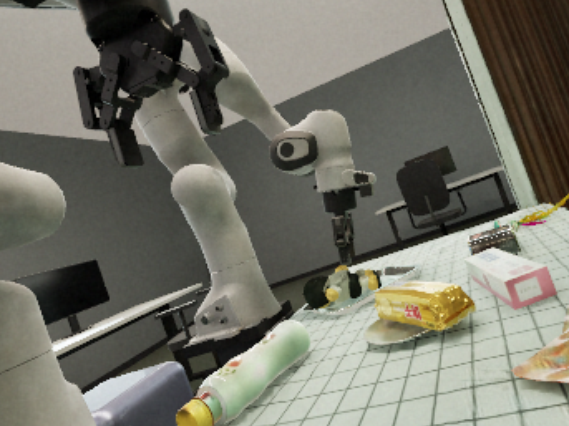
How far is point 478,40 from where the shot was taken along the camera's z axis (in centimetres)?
103.0

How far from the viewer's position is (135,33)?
1.183ft

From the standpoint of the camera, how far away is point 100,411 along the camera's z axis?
0.690 meters

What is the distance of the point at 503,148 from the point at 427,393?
973 mm

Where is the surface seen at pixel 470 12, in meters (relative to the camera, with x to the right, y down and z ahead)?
(0.571, -0.610, 1.019)

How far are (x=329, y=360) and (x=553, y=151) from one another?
79.8 cm

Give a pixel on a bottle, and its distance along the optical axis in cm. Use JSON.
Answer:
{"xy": [274, 357], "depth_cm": 55.4}

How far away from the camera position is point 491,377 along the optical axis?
1.094 feet

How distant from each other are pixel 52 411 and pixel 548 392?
0.514m

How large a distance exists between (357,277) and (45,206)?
558 millimetres

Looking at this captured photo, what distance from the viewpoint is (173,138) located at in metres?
0.926

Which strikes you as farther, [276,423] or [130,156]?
[276,423]

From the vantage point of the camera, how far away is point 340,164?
0.792m

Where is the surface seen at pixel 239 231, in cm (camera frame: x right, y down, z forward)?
(-8.5, 3.8, 93.1)

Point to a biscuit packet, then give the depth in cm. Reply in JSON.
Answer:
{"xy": [432, 305], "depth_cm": 45.2}

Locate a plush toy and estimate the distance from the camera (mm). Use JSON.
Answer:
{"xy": [345, 285], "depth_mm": 807}

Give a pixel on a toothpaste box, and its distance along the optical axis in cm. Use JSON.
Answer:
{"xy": [505, 279], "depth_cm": 44.8}

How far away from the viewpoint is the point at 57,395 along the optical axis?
508 millimetres

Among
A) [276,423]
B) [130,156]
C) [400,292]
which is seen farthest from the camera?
[400,292]

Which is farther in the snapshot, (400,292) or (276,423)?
(400,292)

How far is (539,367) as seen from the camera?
30.2cm
